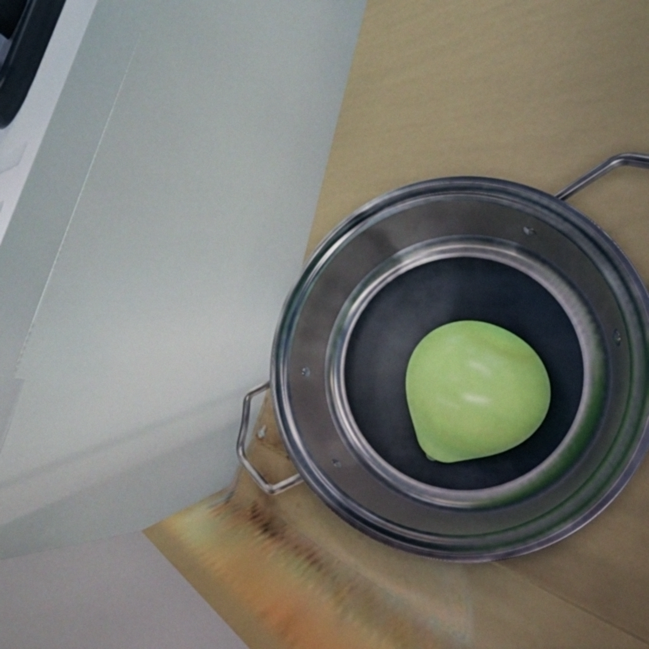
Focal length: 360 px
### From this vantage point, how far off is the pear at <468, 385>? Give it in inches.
3.1 inches.

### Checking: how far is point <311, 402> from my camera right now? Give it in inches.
5.0 inches.

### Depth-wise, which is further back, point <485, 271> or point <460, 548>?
Point <485, 271>.

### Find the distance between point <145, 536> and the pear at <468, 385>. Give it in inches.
4.7 inches.

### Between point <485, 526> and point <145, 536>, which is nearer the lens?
Point <485, 526>.

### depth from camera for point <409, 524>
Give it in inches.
3.6 inches.

